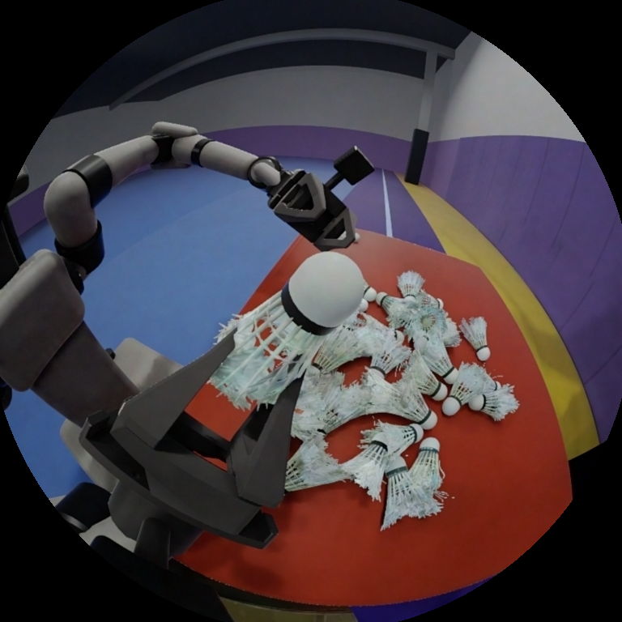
Measured from the camera, the white shuttlecock at (339, 283) is 0.068 m away.
In camera coordinates, the surface at (169, 394) has a depth of 0.069 m.
Of the two, the surface at (287, 450) and the surface at (437, 329), the farther is the surface at (437, 329).
The 3D distance between the white shuttlecock at (339, 283) and the surface at (437, 329) comes to 0.352 m.
Of the two, the surface at (395, 439) and the surface at (308, 311), the farther is the surface at (395, 439).
